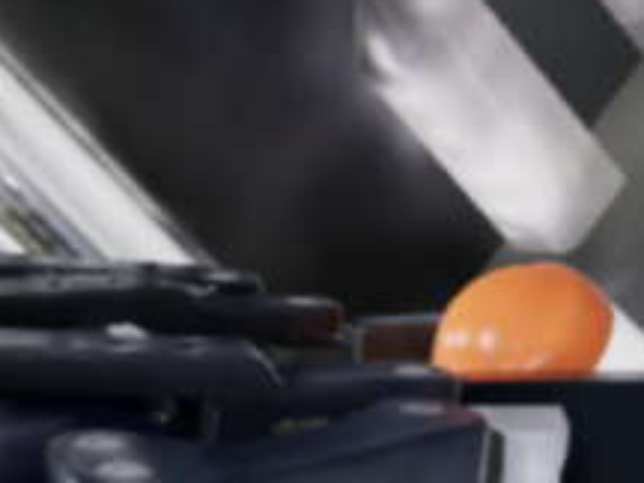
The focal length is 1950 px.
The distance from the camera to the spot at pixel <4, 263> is 0.301 metres.
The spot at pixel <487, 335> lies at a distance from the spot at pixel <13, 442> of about 0.078 metres.
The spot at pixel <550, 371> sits 0.264 metres from the camera.
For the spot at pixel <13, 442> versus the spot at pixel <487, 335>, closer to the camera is the spot at pixel <13, 442>.
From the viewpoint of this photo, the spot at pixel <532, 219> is 0.447 metres away.
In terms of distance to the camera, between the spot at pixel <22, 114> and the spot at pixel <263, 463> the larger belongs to the spot at pixel <22, 114>.
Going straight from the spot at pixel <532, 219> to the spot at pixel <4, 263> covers 0.176 metres.
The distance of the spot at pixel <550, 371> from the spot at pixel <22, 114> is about 0.201 metres.
